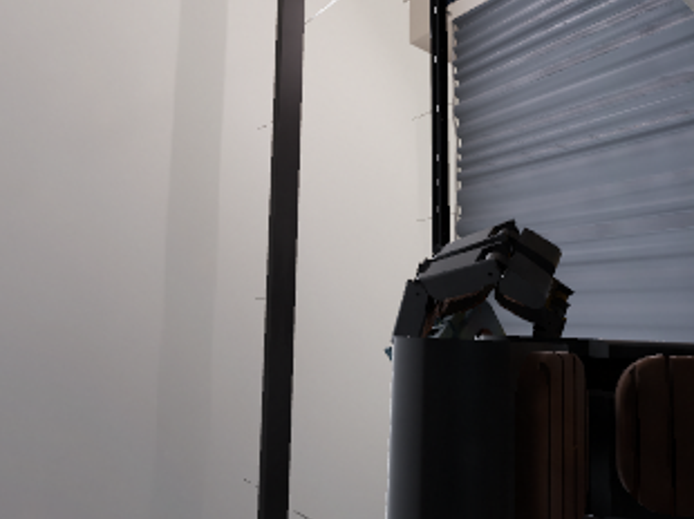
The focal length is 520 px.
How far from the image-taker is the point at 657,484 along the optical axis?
0.176 feet

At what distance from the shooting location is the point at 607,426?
5.8 centimetres

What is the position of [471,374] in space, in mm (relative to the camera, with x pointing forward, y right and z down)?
(41, 10, 9)

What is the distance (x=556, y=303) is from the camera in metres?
0.326

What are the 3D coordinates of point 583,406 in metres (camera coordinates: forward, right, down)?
(0.051, 0.025, 0.015)

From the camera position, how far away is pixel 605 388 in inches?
2.69

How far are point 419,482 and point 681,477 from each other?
0.034 metres

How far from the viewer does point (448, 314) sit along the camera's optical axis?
1.155ft

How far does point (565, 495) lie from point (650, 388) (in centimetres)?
1.9

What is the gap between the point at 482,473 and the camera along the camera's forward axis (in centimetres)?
4.0

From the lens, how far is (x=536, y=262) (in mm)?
275

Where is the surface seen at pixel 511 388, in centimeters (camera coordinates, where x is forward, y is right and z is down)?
(4.3, 1.4, 1.1)

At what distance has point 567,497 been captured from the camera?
0.150 feet

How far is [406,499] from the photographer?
42 millimetres
